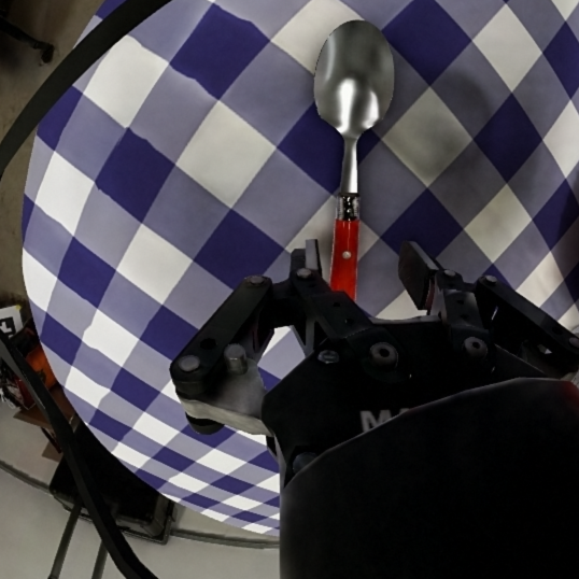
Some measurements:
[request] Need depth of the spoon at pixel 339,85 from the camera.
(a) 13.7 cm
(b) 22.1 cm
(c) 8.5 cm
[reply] a
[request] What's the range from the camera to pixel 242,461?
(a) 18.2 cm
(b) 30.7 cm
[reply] b
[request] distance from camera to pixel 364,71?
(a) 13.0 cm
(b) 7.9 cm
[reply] a
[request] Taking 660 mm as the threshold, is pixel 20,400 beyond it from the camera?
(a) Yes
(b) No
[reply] a
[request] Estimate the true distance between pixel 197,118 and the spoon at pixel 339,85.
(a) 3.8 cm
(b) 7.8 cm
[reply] b
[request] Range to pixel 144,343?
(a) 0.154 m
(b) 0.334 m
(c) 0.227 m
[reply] c
